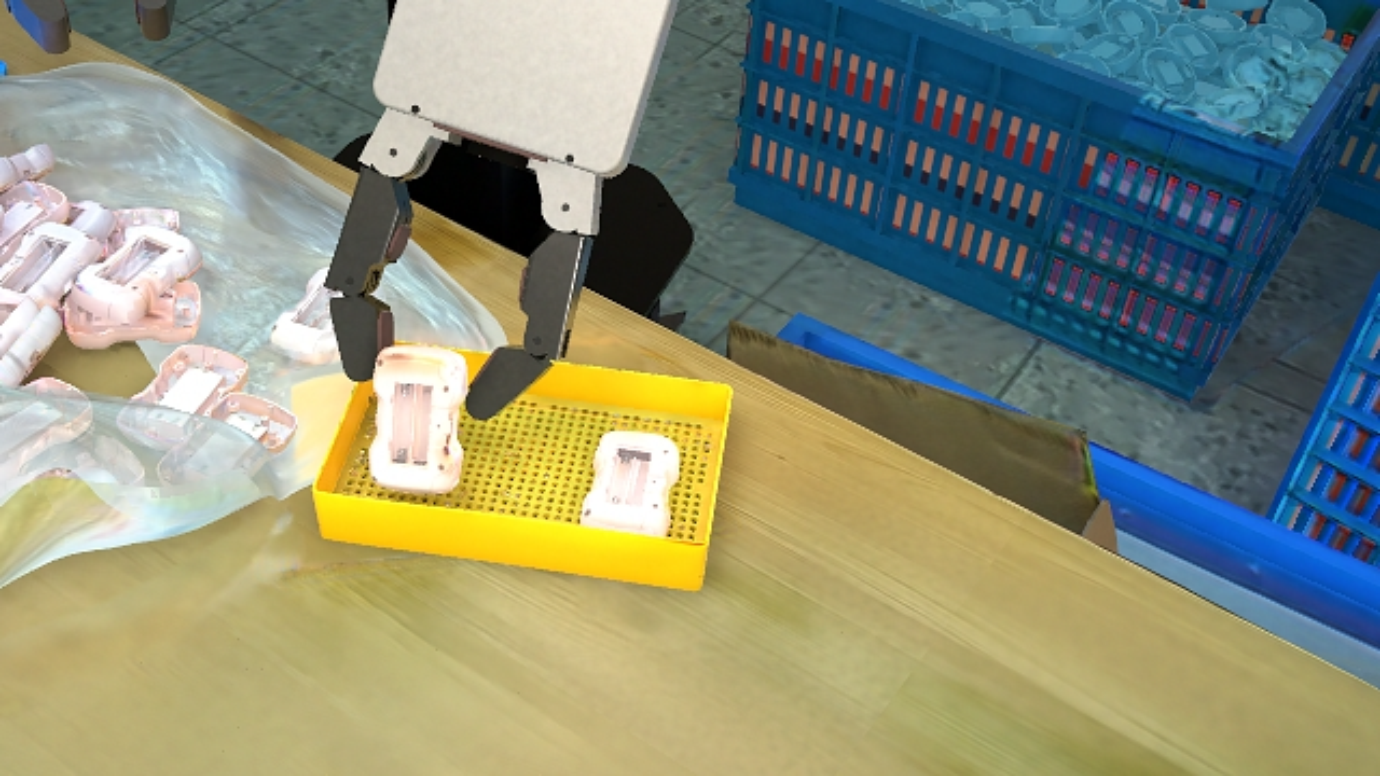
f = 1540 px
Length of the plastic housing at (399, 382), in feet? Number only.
0.3

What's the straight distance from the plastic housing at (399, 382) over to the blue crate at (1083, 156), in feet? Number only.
4.8

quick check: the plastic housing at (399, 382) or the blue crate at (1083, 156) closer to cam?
plastic housing

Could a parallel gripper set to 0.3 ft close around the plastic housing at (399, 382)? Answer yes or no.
Yes.

